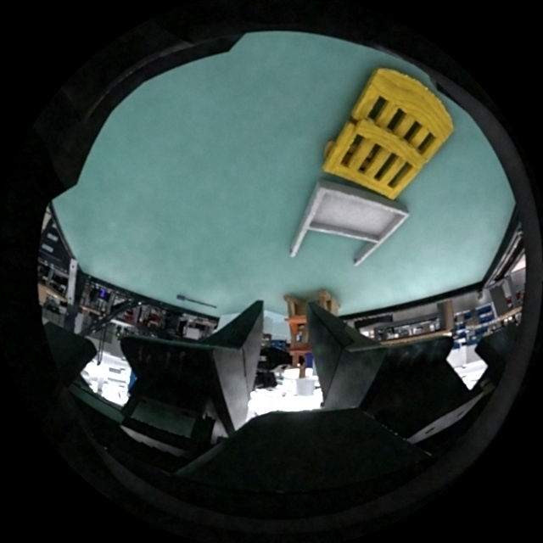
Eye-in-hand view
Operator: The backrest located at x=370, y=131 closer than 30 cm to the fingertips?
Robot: yes
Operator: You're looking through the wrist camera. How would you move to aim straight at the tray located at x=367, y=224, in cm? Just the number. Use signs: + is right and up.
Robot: (8.6, 4.5)
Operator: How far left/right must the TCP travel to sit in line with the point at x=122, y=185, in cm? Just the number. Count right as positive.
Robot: -16.2
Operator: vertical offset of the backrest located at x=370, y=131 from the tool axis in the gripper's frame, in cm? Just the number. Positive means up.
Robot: 11.1
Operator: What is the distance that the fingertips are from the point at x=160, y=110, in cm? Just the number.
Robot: 15.9
